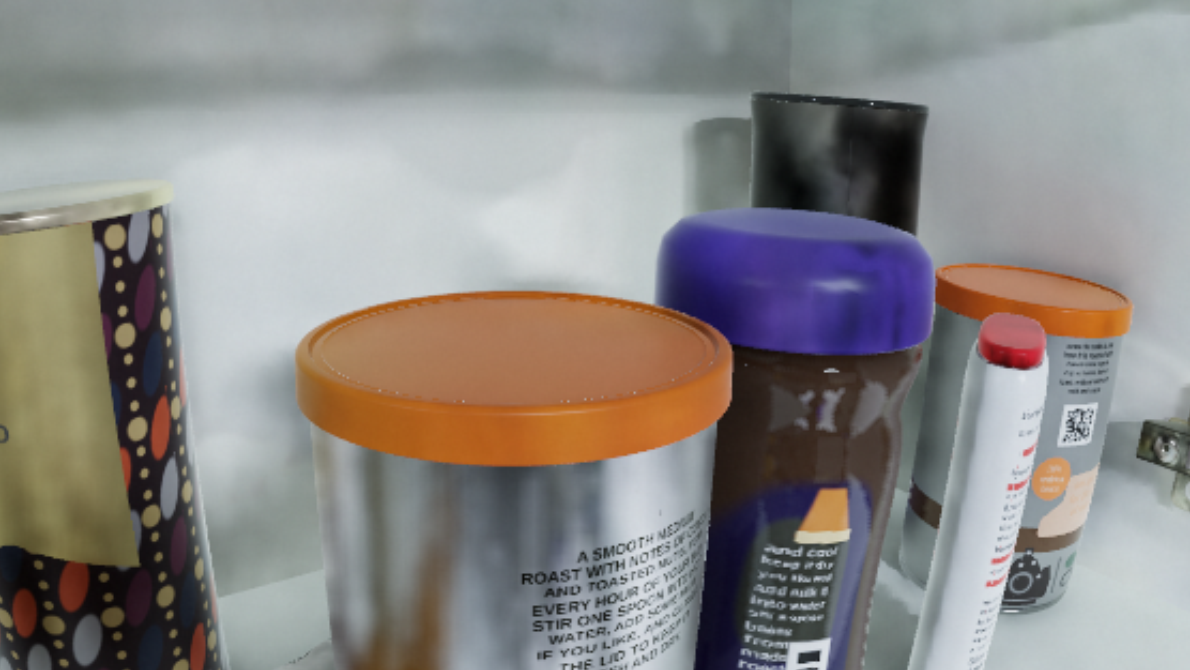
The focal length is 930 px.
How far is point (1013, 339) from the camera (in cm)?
21.8
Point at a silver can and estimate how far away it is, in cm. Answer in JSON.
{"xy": [448, 604], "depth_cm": 14.1}
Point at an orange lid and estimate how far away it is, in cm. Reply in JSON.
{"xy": [531, 349], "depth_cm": 15.7}
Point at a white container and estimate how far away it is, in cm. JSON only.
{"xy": [1013, 416], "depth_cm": 21.1}
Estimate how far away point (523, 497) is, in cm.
13.3
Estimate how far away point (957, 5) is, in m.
0.332
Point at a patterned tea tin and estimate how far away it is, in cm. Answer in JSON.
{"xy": [43, 437], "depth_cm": 20.2}
